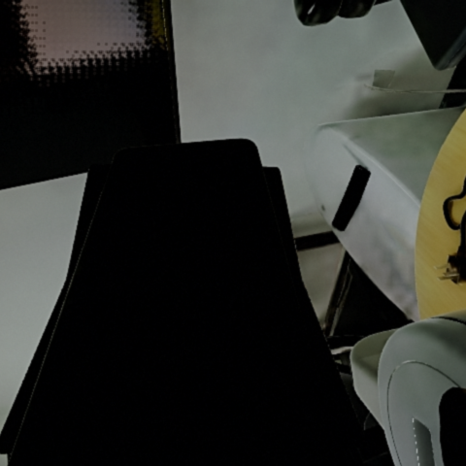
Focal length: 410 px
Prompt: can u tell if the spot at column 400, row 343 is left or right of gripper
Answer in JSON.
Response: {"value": "right"}

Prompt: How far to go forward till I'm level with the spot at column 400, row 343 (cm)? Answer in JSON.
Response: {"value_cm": 11.8}

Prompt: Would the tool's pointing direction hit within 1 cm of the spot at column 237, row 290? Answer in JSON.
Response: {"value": false}

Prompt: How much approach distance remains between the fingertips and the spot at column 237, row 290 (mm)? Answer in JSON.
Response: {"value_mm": 9}

